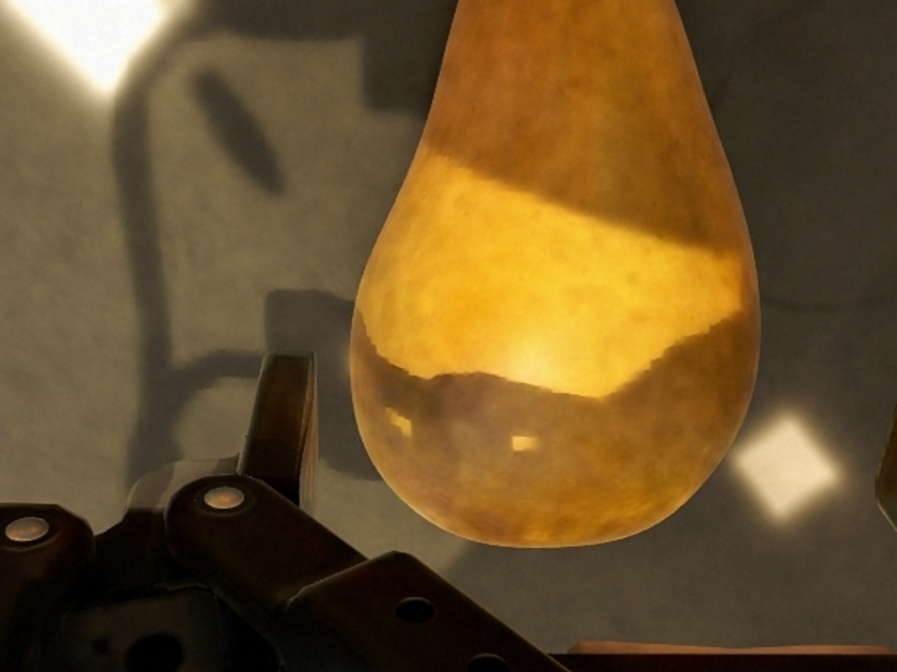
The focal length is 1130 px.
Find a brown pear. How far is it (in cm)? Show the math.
Pixel: (531, 294)
Endpoints: (380, 233), (749, 233)
Apparent size = 749 - 380 = 369 px
True size ≈ 5.4 cm
Depth = focal length × true size / apparent size = 1130 × 5.4 / 369 = 16.5 cm
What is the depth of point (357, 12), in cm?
19.0
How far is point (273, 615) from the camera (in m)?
0.098
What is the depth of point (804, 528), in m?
0.244
